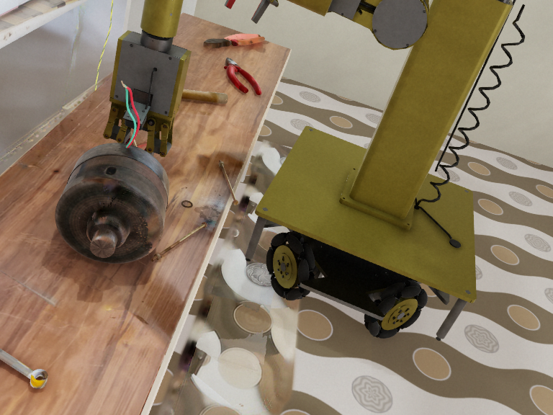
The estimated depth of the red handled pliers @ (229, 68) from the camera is 136.2 centimetres.
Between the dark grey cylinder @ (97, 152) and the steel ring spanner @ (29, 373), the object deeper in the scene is the dark grey cylinder.
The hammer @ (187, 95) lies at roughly 119.1 centimetres from the camera.
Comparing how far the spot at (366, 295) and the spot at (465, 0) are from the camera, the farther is the spot at (366, 295).
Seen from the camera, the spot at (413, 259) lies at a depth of 128.5 centimetres.
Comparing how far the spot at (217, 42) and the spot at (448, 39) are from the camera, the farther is the spot at (217, 42).
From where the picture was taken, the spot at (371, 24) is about 76.9 centimetres away.
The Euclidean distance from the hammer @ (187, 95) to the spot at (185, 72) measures 37.8 centimetres.
